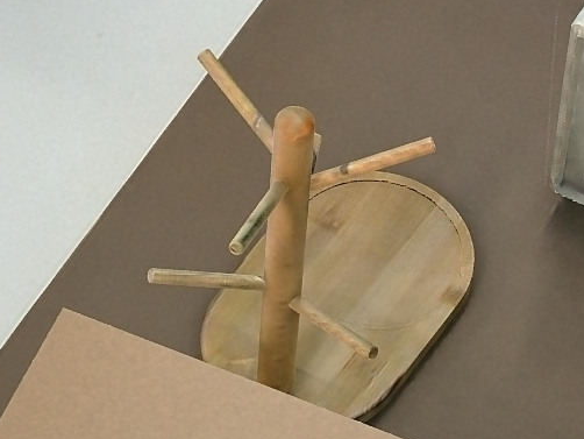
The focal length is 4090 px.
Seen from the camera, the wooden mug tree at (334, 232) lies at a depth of 2.74m.
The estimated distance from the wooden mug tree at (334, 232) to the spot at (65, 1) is 0.27m.
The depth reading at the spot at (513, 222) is 2.76m.
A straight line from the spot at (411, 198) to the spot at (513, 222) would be 0.07m long.
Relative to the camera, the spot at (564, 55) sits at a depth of 2.85m.
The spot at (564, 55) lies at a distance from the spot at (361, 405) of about 0.34m.
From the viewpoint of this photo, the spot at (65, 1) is 2.85m away.
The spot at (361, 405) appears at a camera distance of 2.66m.
